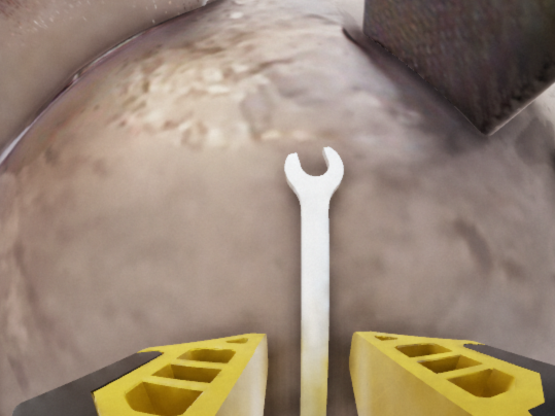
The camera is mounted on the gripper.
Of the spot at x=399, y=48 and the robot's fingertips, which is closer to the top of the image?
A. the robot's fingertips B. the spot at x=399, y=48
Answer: B
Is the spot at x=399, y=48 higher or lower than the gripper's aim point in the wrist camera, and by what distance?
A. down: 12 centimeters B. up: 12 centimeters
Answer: B
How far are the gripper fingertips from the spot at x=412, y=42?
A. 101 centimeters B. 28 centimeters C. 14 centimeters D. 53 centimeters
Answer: C
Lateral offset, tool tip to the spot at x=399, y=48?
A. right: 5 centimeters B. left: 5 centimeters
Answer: A
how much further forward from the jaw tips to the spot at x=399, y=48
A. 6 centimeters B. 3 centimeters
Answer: A
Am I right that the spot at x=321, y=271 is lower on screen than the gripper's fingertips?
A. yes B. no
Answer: B
